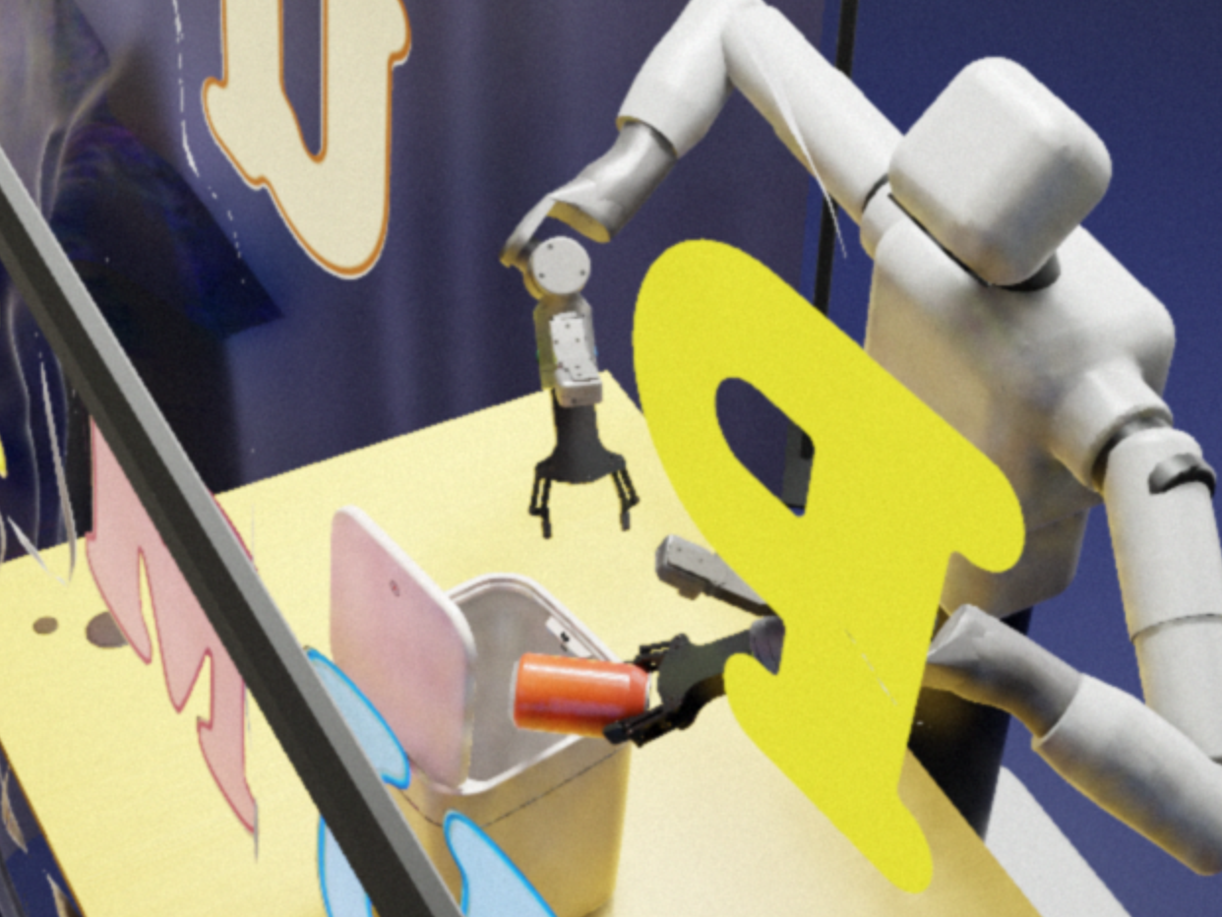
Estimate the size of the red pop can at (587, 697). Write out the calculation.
Actual span ≈ 11.6 cm
Opposite edges: (510, 689), (648, 704)
Span in the image = √((648 - 510)² + (704 - 689)²) = 139 px
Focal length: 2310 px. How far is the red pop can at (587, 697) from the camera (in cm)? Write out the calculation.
Depth = focal length × actual span / span in the image = 2310 × 11.6 / 139 = 192.8 cm
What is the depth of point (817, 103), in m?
2.259
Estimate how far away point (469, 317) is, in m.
3.148
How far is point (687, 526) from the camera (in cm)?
264.2
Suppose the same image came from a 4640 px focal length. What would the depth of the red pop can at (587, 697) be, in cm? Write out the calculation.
Depth = focal length × actual span / span in the image = 4640 × 11.6 / 139 = 387.2 cm
